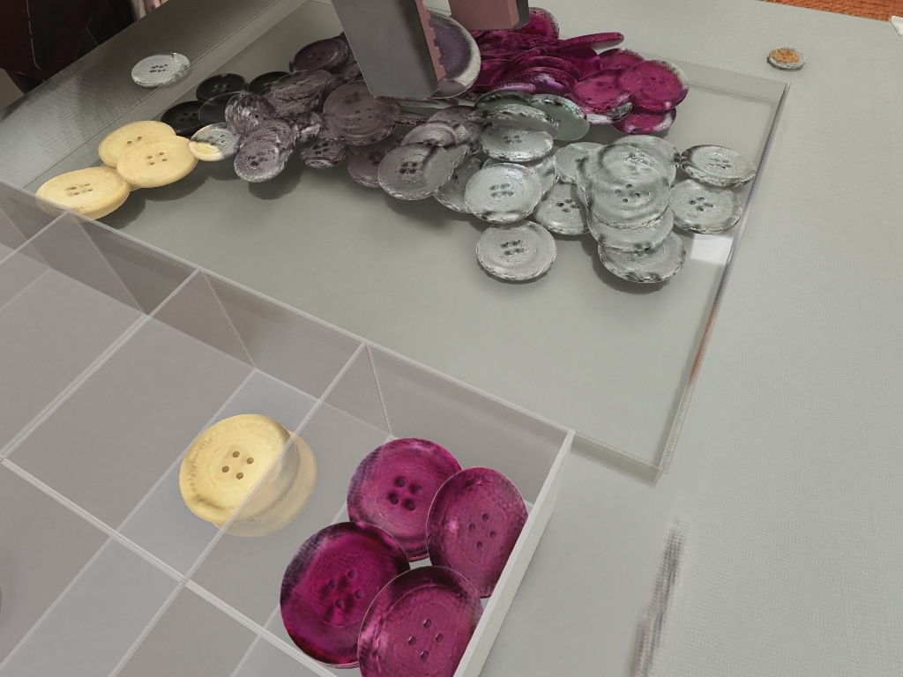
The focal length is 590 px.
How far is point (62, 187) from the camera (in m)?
0.213
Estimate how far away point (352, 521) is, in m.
0.135
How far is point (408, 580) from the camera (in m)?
0.121
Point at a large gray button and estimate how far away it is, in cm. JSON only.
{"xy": [508, 256], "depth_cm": 19.7}
